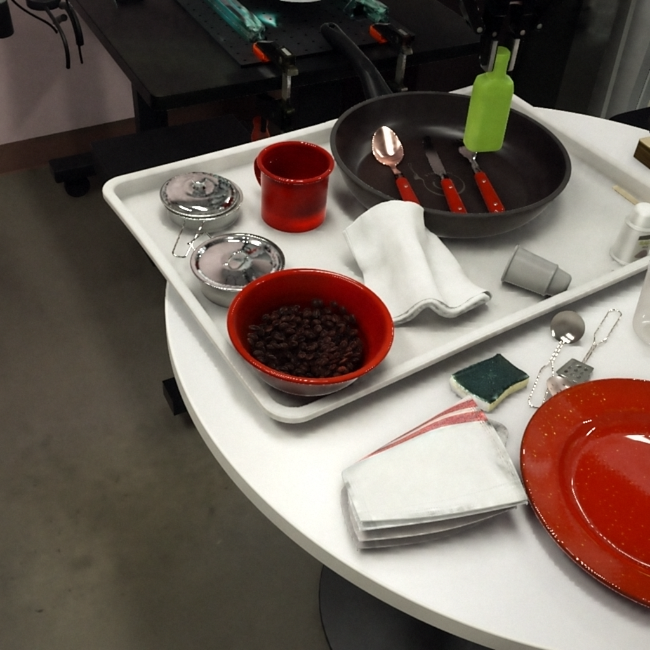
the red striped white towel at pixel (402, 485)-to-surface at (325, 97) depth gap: 66.4 centimeters
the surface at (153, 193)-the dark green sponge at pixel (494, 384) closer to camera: The dark green sponge at pixel (494, 384)
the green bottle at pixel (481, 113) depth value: 90.3 centimeters
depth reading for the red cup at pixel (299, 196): 95.1 centimeters
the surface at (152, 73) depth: 117.1 centimeters
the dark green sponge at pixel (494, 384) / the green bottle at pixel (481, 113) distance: 31.0 centimeters
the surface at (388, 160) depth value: 111.3 centimeters
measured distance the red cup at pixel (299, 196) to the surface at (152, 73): 37.6 centimeters
